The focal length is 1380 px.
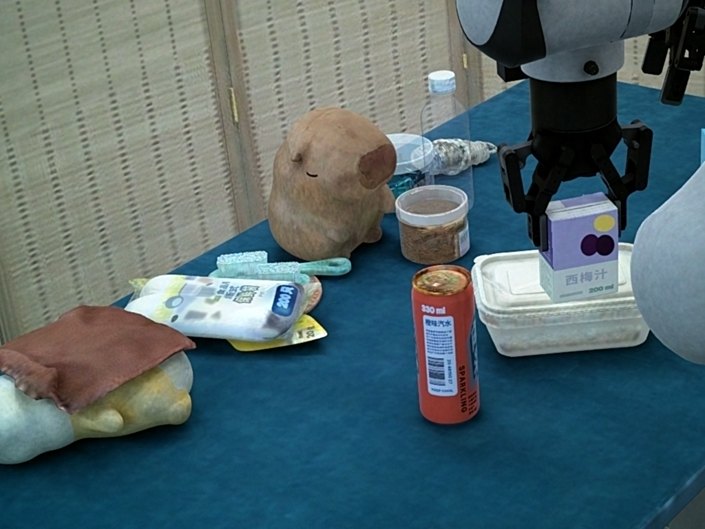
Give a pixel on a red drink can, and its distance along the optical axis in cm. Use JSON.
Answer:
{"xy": [439, 372], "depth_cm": 126.6}

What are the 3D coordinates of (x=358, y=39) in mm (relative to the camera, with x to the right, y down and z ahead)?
(10, -385, 2362)

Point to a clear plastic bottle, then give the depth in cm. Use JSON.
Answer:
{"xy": [438, 112], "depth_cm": 164.3}

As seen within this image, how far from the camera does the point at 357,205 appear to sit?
1.60 m

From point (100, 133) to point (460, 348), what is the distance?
3.321 feet

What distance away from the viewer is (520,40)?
1.01 meters

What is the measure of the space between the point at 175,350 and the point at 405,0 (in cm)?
123.5

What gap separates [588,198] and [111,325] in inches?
18.65

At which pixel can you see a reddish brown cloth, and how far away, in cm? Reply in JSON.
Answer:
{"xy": [124, 341], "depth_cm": 131.8}

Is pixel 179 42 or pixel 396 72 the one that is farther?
pixel 396 72

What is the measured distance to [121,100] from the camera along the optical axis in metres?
2.11

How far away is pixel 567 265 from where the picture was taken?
1.25 m

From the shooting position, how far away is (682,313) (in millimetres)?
773

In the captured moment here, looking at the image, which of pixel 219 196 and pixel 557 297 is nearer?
pixel 557 297

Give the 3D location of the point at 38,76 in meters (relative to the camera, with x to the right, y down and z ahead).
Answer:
(-0.457, -0.273, 2.004)

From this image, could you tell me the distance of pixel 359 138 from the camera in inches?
61.12

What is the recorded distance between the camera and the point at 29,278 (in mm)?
2094

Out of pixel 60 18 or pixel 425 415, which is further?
pixel 60 18

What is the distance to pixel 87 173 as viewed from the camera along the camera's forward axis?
2106 mm

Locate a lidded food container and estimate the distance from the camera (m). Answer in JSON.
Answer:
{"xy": [512, 340], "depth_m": 1.376}

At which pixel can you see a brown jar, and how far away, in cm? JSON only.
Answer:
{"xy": [442, 247], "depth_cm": 158.1}

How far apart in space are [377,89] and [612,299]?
1146 millimetres

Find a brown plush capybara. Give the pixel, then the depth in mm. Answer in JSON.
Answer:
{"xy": [344, 206], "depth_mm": 1580}
